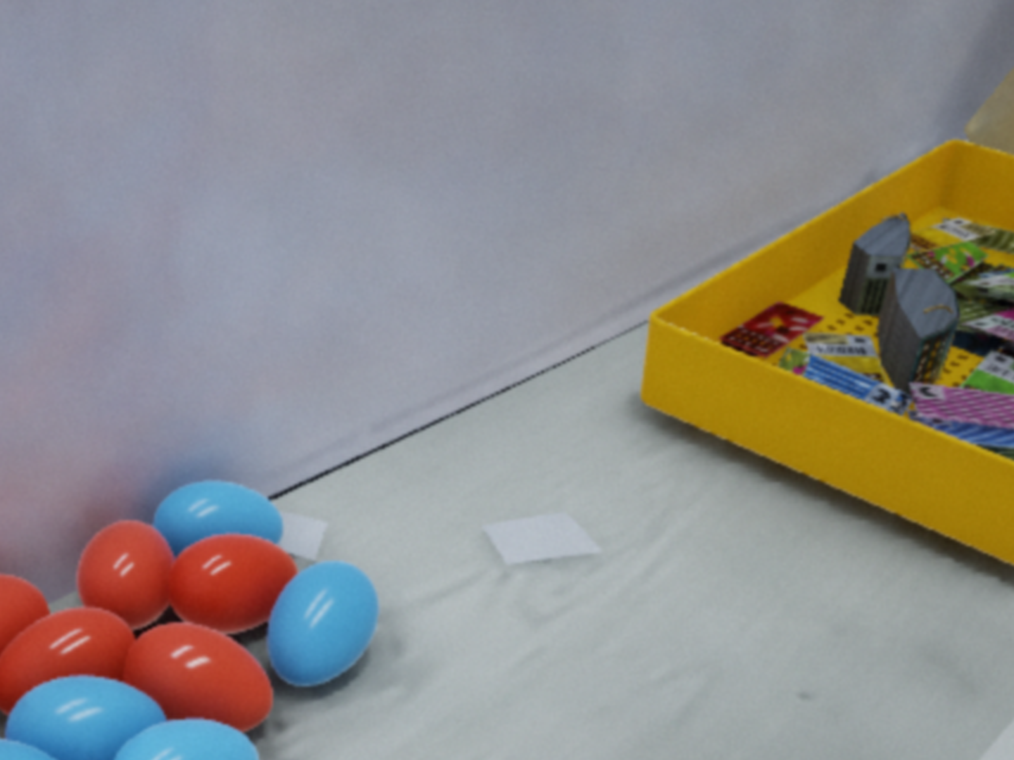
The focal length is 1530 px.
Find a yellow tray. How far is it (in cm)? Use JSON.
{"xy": [689, 357], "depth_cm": 51.3}
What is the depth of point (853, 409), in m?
0.478
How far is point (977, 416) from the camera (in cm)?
51.3
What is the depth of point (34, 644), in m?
0.393
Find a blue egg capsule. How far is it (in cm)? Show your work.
Pixel: (328, 594)
Endpoints: (292, 683), (351, 565)
Apparent size = sqrt((351 - 292)^2 + (683 - 565)^2) = 132 px
Real size: about 3.7 cm
Depth = focal length * real size / apparent size = 1530 * 3.7 / 132 = 42.9 cm
